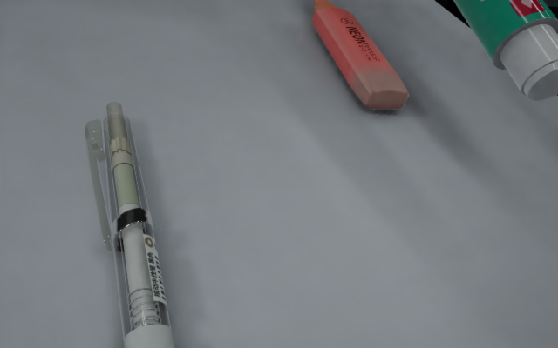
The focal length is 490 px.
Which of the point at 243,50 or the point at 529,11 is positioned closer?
the point at 529,11

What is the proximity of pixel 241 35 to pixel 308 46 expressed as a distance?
0.037m

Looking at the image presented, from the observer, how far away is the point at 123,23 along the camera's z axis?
23.6 centimetres

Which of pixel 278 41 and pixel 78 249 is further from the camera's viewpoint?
pixel 278 41

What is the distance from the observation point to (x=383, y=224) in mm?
177

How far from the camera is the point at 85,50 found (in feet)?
0.697

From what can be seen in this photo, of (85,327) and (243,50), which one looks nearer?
(85,327)

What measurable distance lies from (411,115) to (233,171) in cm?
10.5

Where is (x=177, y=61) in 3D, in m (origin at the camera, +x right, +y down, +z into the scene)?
(-0.047, -0.052, 0.224)

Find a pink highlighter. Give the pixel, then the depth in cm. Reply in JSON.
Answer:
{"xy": [361, 70], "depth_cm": 23.2}

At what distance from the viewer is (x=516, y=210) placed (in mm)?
202

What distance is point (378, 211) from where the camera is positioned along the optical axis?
7.15 inches

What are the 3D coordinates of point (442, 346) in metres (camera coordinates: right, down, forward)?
(0.049, 0.052, 0.145)

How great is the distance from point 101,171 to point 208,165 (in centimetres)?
3.7

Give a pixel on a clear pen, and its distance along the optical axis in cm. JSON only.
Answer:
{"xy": [146, 301], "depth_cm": 12.0}

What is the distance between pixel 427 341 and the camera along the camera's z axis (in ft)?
0.476

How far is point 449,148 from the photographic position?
224 mm

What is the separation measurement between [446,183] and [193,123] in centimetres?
10.8

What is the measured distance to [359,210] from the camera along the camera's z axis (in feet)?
0.590
